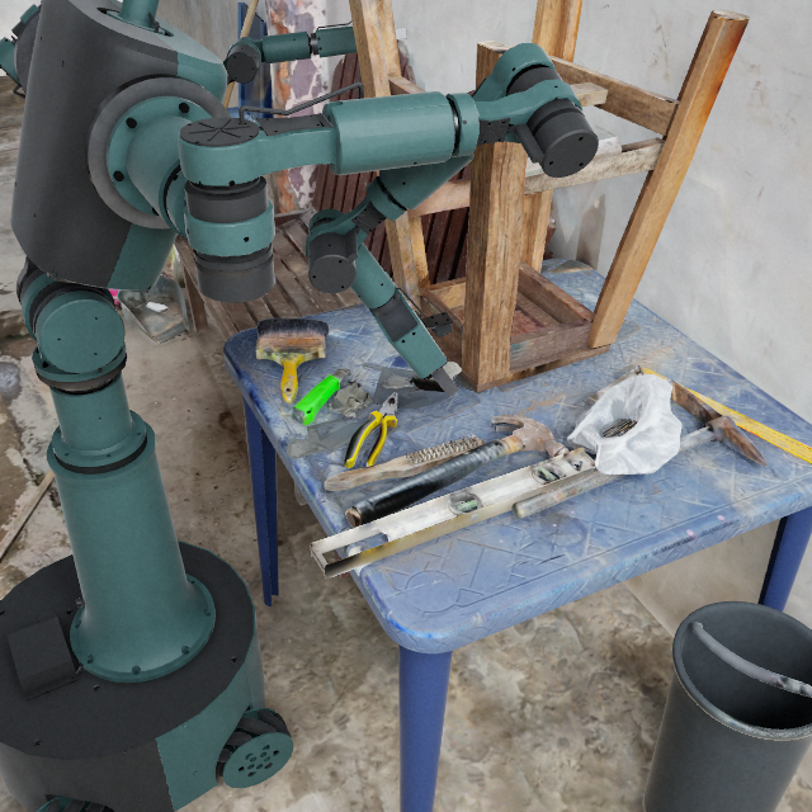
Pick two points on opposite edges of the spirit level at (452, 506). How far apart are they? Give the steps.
Actual size ≈ 5.3 cm
Edge pixels: (447, 493), (460, 528)
Size in the image = √((460 - 447)² + (528 - 493)²) = 37 px
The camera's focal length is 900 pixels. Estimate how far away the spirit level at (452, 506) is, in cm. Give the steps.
Distance from the camera = focal length × actual size / size in the image = 900 × 5.3 / 37 = 128.9 cm
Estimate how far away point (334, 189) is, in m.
2.733
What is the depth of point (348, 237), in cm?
102.1
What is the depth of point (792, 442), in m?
1.379
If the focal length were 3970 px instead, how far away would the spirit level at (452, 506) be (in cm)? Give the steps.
Distance from the camera = focal length × actual size / size in the image = 3970 × 5.3 / 37 = 568.7 cm
